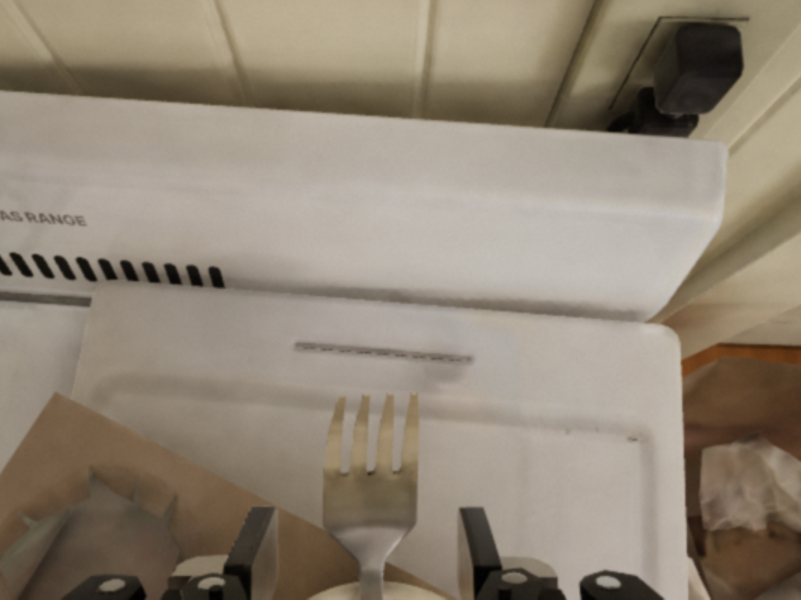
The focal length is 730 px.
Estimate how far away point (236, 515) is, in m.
0.257
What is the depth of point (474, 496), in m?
0.332
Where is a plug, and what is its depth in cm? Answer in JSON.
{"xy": [716, 62], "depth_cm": 26.8}
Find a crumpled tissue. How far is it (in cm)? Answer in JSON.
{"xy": [761, 481], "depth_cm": 55.6}
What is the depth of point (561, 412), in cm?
34.5
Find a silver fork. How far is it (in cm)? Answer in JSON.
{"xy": [355, 500], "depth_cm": 20.7}
